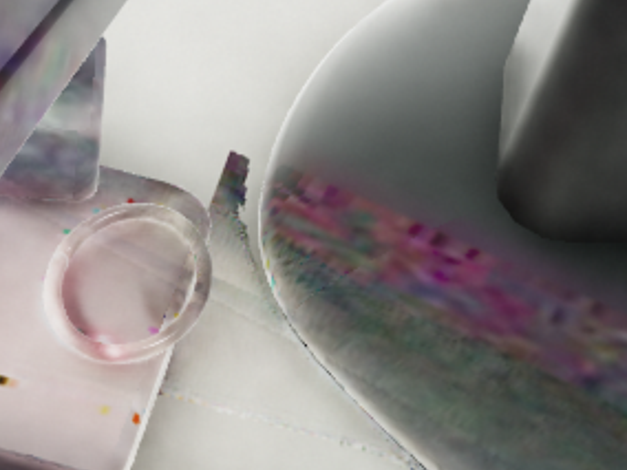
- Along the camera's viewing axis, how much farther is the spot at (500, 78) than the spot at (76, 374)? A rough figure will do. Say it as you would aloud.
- five centimetres
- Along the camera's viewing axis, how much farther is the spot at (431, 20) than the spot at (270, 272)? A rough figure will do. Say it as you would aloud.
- five centimetres
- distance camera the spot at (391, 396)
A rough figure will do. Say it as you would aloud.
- sixteen centimetres
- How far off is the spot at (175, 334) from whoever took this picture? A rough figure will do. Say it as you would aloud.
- sixteen centimetres
